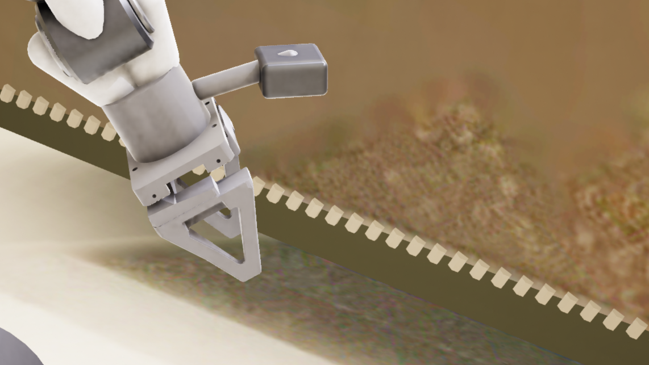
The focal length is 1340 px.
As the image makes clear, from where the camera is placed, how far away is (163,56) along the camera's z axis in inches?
32.27

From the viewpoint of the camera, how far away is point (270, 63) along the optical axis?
2.756ft

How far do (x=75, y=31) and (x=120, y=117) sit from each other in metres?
0.081

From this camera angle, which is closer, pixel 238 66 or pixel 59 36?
pixel 59 36

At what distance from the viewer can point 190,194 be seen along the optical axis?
2.740ft

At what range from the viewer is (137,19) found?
2.547ft

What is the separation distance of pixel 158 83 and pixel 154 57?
0.017 m

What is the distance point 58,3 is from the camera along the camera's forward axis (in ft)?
2.471

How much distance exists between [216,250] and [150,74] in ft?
0.399

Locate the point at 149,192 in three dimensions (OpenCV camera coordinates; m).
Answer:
(-0.107, 0.006, 0.823)

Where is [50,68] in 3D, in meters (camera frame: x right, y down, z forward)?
(-0.162, -0.067, 0.793)

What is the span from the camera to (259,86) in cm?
85.5

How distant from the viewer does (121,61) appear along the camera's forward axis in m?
0.789

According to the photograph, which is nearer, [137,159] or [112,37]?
[112,37]

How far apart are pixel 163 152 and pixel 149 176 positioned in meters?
0.020

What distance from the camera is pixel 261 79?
33.25 inches

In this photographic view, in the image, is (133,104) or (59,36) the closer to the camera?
(59,36)

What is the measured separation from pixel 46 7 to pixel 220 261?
20.1cm

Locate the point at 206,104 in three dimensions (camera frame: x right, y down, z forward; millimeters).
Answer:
(-78, -51, 885)

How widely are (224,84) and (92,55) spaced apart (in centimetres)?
10.4

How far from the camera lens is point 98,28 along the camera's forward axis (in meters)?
0.767
